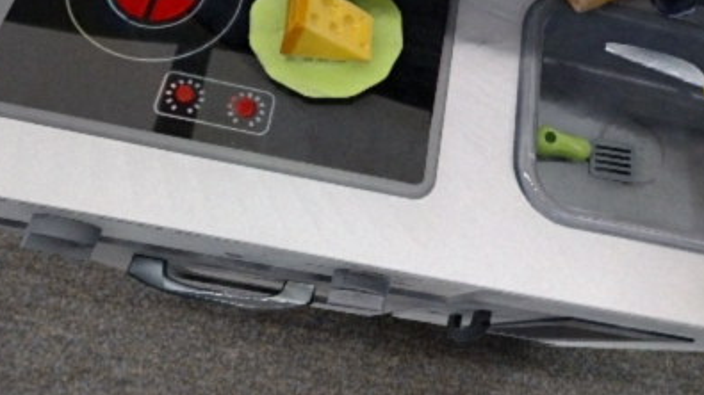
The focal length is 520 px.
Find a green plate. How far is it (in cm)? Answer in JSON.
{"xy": [264, 24], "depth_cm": 33.6}
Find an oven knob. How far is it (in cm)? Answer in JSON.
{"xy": [348, 283], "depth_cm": 32.5}
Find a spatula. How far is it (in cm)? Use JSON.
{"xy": [551, 145], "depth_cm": 39.8}
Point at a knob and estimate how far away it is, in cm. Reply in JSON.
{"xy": [66, 232], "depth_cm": 30.7}
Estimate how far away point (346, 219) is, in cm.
30.9
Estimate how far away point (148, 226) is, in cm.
29.7
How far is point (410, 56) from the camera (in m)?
0.353
